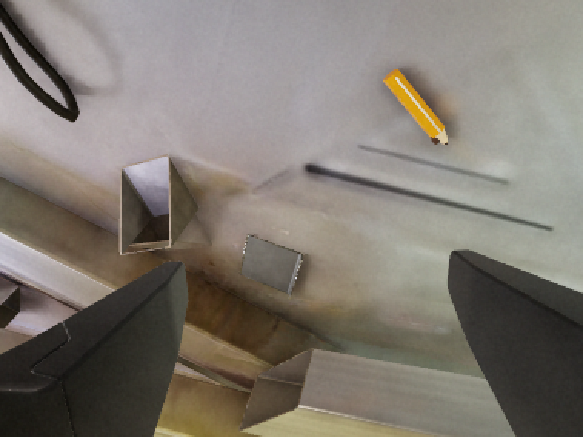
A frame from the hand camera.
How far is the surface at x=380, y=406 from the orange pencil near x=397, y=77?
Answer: Around 19.7 centimeters, point to point.
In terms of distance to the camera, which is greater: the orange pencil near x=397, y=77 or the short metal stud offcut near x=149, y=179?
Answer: My answer is the short metal stud offcut.
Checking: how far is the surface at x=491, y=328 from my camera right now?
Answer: I'd say 9.2 centimeters.
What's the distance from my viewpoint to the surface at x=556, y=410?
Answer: Estimated at 7.6 centimeters.
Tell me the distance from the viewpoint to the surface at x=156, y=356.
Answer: That's 9.0 centimeters.
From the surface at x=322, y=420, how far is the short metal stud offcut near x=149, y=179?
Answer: Just about 20.2 centimeters.
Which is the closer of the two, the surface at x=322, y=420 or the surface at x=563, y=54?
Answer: The surface at x=563, y=54 is in front.
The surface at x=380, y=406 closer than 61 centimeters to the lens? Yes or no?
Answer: Yes.
